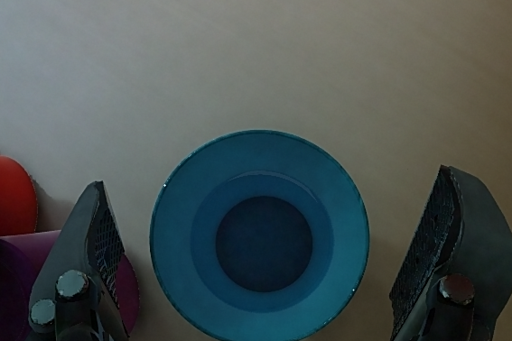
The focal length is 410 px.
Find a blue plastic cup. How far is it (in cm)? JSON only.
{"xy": [271, 251], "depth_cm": 16.9}
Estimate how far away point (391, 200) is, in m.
0.216
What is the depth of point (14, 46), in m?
0.249
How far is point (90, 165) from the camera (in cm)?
22.5
